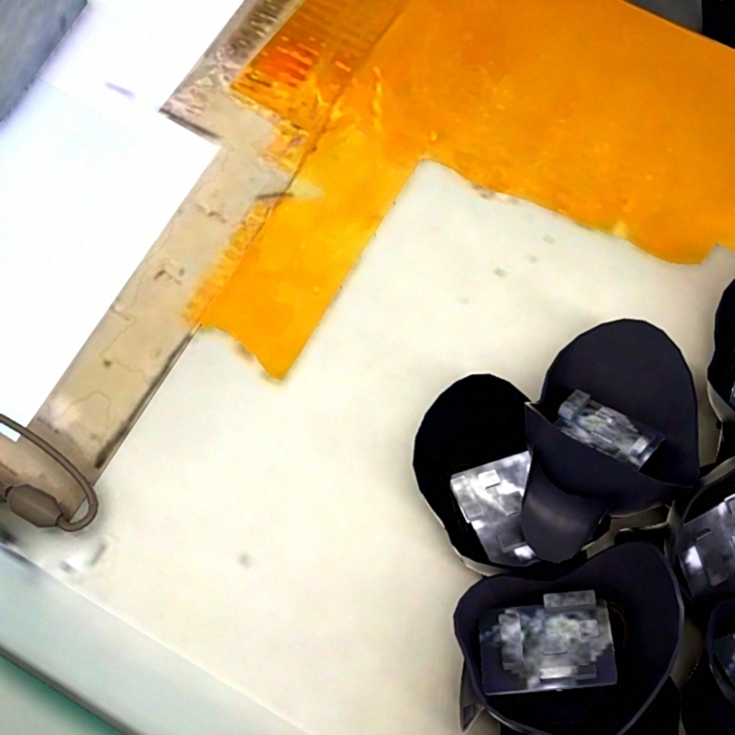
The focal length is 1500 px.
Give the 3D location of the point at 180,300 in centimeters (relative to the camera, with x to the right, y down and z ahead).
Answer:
(-9.2, -3.3, 73.5)

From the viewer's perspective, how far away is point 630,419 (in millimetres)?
657

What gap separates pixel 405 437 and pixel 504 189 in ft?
0.459

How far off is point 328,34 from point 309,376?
7.60 inches

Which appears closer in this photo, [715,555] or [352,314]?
[715,555]

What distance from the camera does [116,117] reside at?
2.542 feet

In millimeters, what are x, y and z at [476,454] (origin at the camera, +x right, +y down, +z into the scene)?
(49, 39, 681)

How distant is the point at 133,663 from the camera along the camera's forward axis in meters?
0.669

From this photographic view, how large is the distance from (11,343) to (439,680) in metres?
0.263

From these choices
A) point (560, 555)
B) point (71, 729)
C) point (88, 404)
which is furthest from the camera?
point (88, 404)

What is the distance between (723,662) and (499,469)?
0.412ft

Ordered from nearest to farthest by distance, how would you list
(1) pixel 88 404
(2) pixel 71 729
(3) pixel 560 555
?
(3) pixel 560 555 < (2) pixel 71 729 < (1) pixel 88 404

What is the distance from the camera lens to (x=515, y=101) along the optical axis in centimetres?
77.0

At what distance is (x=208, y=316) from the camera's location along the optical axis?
2.398ft

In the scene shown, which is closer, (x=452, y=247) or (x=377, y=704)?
(x=377, y=704)

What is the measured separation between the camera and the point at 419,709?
25.87 inches

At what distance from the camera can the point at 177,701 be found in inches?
26.07

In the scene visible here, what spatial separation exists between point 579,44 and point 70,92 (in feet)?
0.875

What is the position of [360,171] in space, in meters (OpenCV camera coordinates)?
(-0.004, -0.099, 0.758)

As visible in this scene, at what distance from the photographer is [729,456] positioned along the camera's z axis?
2.210 ft

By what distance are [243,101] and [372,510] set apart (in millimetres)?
230

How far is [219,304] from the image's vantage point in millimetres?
733
